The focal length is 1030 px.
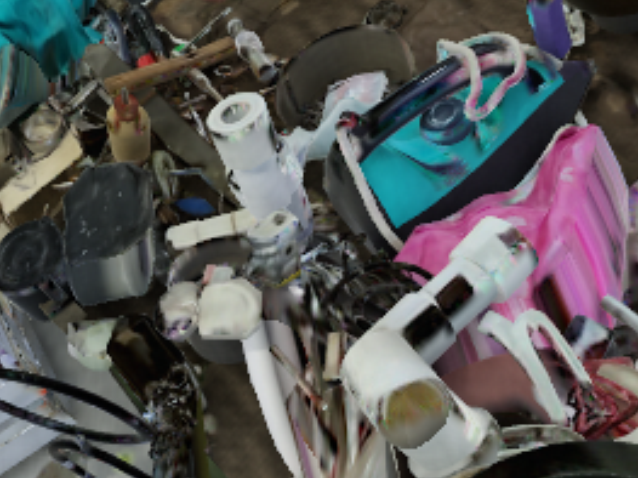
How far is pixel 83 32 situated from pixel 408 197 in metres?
0.482

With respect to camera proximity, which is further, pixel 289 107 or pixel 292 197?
pixel 289 107

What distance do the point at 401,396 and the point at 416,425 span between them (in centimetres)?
2.0

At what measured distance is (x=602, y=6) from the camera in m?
0.910

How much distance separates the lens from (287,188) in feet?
2.819

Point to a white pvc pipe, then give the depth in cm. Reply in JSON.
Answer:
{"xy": [510, 258], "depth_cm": 73.1}

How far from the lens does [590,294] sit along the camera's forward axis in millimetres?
783

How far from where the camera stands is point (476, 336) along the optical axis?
76.9 centimetres

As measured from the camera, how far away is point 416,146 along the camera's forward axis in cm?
88.2

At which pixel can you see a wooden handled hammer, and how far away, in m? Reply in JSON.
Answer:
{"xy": [129, 81], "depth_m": 1.060}

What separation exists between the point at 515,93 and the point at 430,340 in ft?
0.894

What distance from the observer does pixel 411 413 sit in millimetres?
627

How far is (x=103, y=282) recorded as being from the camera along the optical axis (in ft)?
3.046

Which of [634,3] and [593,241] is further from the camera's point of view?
[634,3]

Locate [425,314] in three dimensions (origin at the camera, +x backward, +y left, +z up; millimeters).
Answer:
(-715, -73, -52)

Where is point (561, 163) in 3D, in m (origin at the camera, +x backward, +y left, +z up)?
(-0.834, -0.191, 0.058)

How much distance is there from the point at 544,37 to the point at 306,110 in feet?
0.818

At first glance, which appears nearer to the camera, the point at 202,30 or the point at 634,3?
the point at 634,3

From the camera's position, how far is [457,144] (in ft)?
2.878
